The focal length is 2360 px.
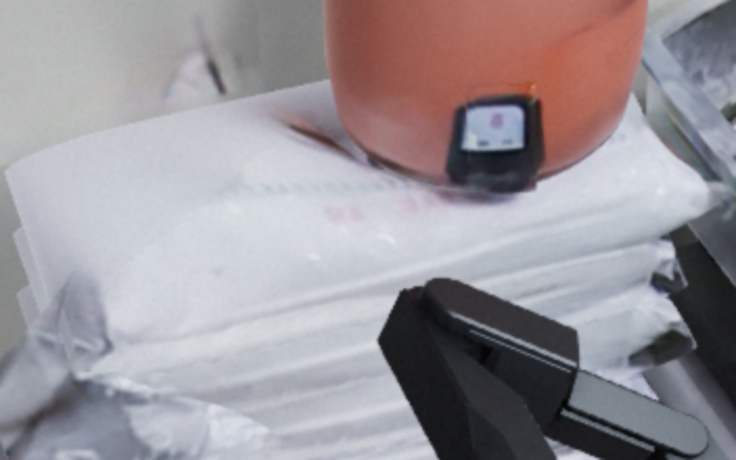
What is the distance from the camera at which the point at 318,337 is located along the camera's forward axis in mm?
2891

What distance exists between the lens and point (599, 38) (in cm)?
278.3

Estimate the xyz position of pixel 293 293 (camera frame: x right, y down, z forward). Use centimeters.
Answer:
(-8.8, 7.6, 281.1)

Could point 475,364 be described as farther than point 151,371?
No

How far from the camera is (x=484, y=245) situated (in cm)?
286.7

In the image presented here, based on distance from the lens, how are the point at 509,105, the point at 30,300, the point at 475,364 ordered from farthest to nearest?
1. the point at 30,300
2. the point at 509,105
3. the point at 475,364

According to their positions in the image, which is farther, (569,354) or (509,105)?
(509,105)

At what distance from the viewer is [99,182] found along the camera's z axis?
296.0 cm

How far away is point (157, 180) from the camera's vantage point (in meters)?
2.952

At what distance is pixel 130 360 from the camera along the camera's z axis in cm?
277.8

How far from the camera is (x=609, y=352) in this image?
302.0cm

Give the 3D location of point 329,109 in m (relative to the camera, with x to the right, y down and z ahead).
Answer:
(-0.050, -0.156, 3.061)

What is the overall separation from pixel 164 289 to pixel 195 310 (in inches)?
1.86

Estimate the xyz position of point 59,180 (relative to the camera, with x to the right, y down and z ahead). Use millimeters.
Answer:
(-387, -62, 2978)

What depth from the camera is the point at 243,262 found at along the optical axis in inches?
111.40

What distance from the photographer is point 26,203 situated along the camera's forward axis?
2980 millimetres

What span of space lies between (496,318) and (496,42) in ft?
1.731

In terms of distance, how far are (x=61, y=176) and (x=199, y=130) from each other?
18.8cm

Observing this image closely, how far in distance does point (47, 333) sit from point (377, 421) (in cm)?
42.7

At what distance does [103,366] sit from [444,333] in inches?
25.21

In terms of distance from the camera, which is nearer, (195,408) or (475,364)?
(475,364)

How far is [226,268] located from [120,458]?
0.263 meters

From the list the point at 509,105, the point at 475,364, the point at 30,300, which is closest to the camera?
the point at 475,364
